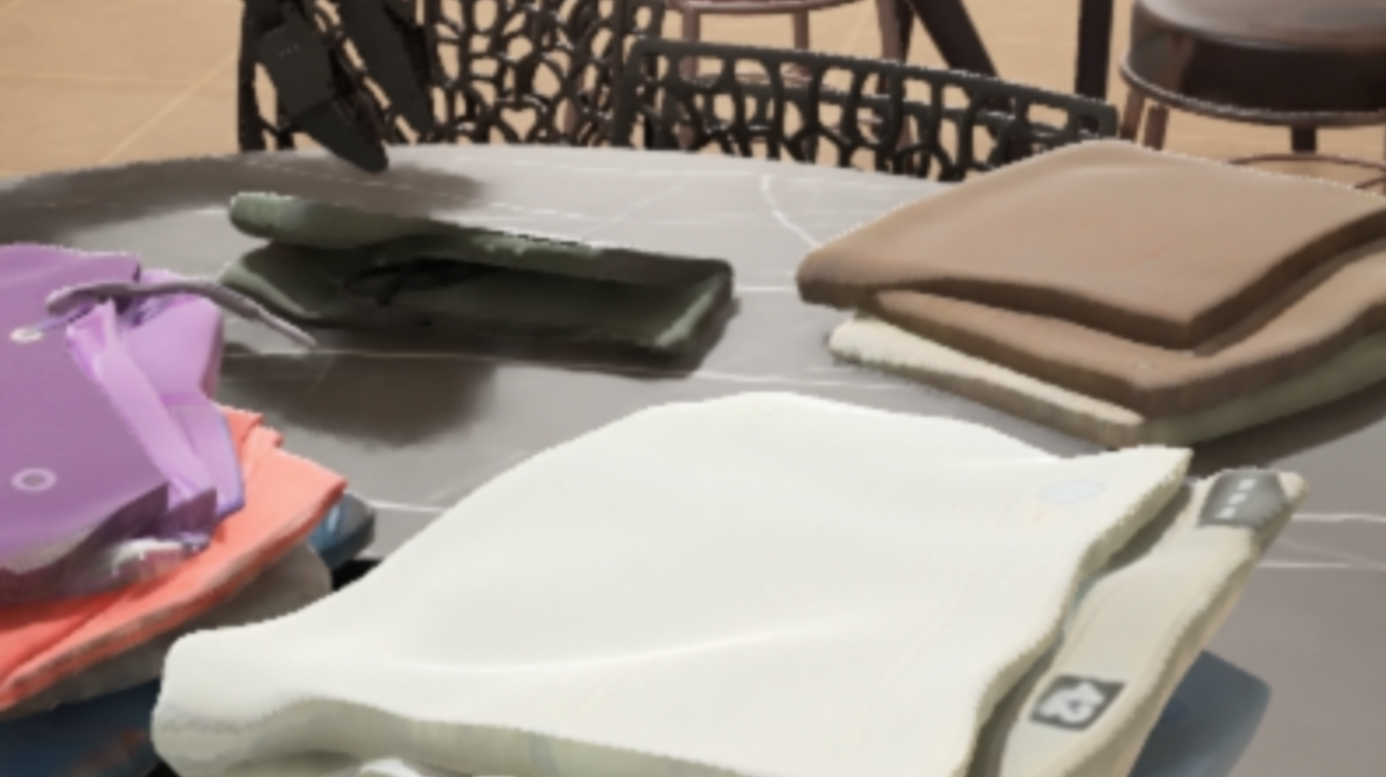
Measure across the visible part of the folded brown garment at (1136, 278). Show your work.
Physical size ≈ 27.6 cm
Edge pixels: (861, 224), (1382, 328)
Apparent size = √((1382 − 861)² + (328 − 224)²) = 531 px
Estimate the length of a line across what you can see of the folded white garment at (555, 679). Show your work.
Physical size ≈ 31.2 cm
Edge pixels: (158, 697), (1203, 650)
Apparent size = √((1203 − 158)² + (697 − 650)²) = 1046 px
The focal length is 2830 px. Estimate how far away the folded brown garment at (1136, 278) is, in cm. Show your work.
Distance = focal length × physical size / apparent size = 2830 × 27.6 / 531 = 147.1 cm
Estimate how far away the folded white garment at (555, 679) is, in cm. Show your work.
Distance = focal length × physical size / apparent size = 2830 × 31.2 / 1046 = 84.4 cm
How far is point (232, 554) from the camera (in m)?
1.061
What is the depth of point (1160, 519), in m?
0.857
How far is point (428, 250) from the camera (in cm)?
148.9
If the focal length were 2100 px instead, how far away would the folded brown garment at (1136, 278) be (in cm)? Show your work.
Distance = focal length × physical size / apparent size = 2100 × 27.6 / 531 = 109.2 cm
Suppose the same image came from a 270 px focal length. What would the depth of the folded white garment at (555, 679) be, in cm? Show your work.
Distance = focal length × physical size / apparent size = 270 × 31.2 / 1046 = 8.1 cm
